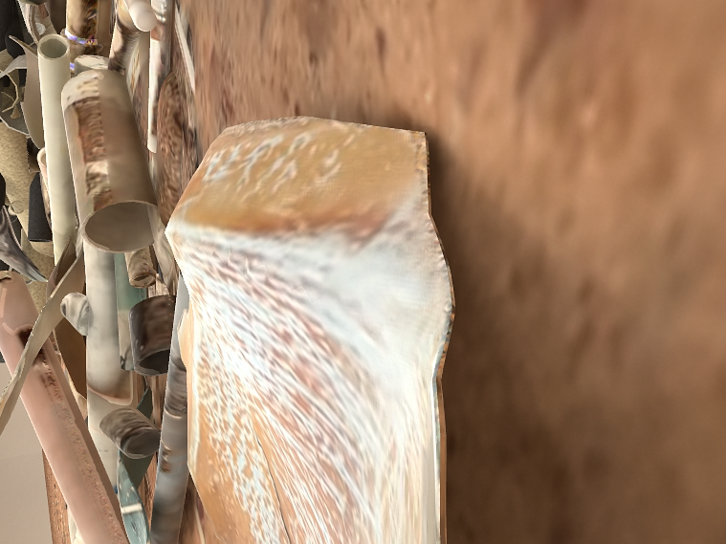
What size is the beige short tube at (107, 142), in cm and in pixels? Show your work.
Actual span ~ 13.4 cm
Opposite edges: (96, 69), (124, 253)
Span in the image = sqrt((124 - 96)**2 + (253 - 69)**2) = 186 px
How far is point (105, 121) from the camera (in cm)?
51.9
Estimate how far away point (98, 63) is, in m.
0.595
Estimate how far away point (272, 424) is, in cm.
25.3
